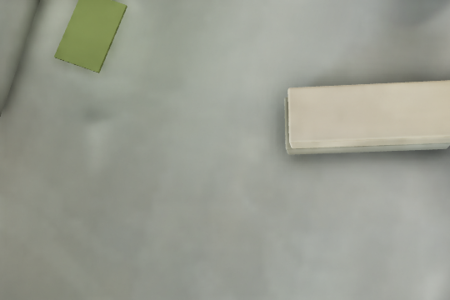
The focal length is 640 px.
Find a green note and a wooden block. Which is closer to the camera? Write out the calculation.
Green note: at (102, 20), depth ≈ 32.6 cm
Wooden block: at (435, 112), depth ≈ 27.3 cm
Compare the depths: 27.3 < 32.6
Closer to the camera: wooden block
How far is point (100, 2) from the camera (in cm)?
32.8
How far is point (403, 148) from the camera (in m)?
0.295
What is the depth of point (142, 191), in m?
0.310
